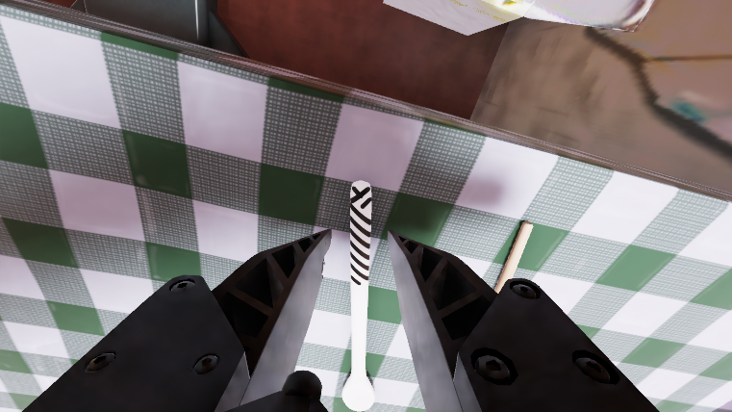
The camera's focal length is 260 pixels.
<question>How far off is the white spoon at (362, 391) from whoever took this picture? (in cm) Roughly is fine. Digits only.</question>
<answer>19</answer>
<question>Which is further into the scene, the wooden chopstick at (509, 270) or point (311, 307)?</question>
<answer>wooden chopstick at (509, 270)</answer>
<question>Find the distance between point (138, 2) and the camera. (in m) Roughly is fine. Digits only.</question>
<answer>0.56</answer>
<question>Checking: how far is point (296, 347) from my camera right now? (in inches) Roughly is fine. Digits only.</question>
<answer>3</answer>
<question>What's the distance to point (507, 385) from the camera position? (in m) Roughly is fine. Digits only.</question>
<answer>0.04</answer>
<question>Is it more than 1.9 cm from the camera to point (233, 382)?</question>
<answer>Yes.</answer>
